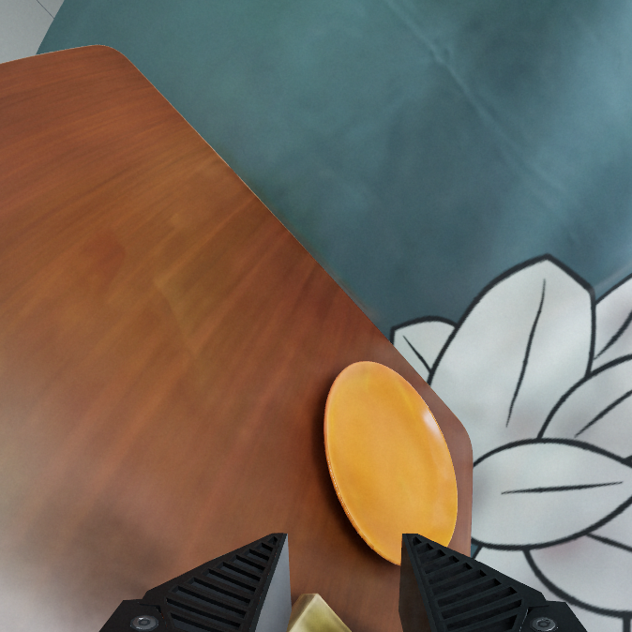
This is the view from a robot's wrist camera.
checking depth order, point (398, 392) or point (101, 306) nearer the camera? Point (101, 306).
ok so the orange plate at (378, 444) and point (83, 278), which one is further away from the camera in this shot The orange plate at (378, 444).
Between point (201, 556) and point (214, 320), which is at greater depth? Point (214, 320).
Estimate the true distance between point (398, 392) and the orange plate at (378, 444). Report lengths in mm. Roughly 72mm.
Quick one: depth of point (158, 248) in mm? Roughly 316mm.
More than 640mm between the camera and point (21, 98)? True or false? False.
